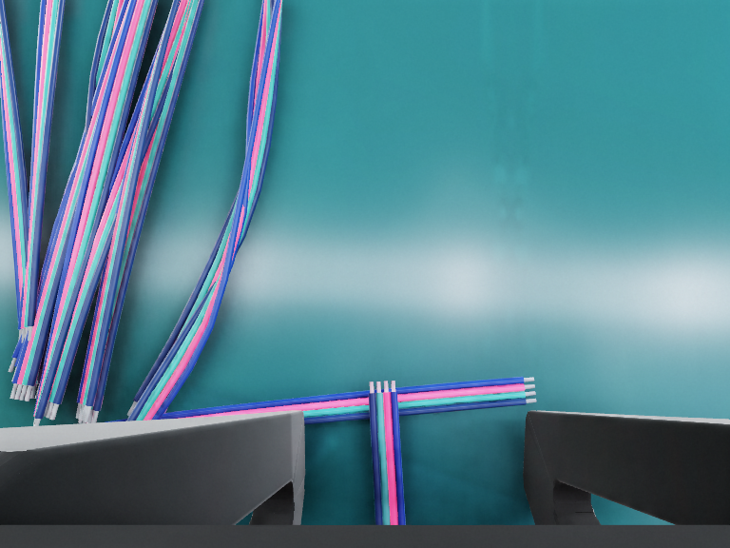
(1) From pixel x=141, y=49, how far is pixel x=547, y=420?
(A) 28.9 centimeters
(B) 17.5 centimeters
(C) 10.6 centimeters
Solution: C
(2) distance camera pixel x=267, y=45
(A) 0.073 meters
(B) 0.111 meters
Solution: B
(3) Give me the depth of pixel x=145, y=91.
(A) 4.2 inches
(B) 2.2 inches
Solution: A
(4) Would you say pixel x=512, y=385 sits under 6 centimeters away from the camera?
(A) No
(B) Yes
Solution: A
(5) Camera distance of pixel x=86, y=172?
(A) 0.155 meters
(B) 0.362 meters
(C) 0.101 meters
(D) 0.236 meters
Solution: C
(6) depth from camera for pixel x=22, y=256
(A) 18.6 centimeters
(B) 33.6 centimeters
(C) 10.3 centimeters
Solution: C
